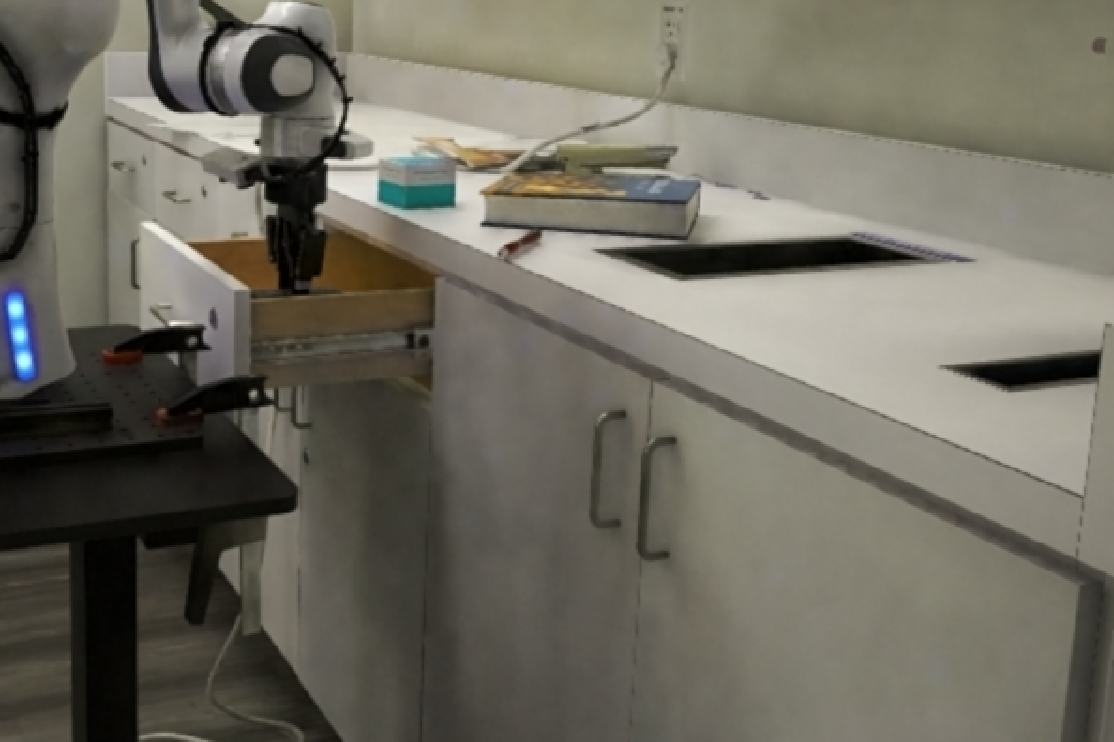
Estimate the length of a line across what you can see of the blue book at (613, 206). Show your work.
True size ~ 24.9 cm
Edge pixels: (483, 200), (697, 210)
Size in pixels = sqrt((697 - 483)**2 + (210 - 200)**2) = 214 px
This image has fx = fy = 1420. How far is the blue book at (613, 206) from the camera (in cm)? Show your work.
Depth = focal length * true size / size in pixels = 1420 * 24.9 / 214 = 165.2 cm
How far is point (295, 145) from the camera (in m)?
1.61
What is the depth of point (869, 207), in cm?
178.9
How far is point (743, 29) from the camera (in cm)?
204.2
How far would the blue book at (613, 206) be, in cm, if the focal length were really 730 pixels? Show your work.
Depth = focal length * true size / size in pixels = 730 * 24.9 / 214 = 84.9 cm
